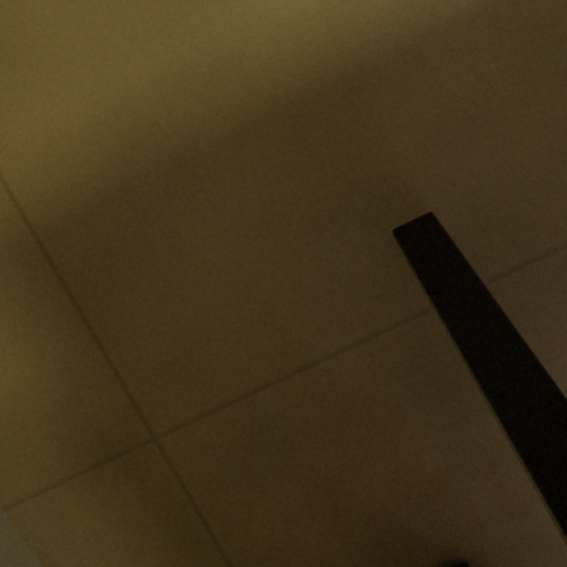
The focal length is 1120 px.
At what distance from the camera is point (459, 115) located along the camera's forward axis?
109.9 cm

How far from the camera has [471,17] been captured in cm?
106.5

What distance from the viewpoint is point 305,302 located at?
3.793 feet

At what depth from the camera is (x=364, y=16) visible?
1055 mm

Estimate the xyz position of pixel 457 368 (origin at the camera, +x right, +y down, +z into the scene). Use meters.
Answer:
(0.179, 0.086, 1.198)

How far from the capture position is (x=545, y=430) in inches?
29.00

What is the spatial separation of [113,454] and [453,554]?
0.389 m

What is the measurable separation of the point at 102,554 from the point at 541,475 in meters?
0.673

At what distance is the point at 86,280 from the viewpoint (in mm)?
1126

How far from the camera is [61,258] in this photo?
3.659 ft

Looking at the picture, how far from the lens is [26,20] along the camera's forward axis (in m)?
1.026

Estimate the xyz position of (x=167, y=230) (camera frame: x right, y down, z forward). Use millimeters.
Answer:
(-116, -53, 1115)

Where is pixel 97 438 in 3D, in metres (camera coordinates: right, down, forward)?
(-0.197, 0.164, 1.192)

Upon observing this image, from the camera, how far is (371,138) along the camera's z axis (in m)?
1.099
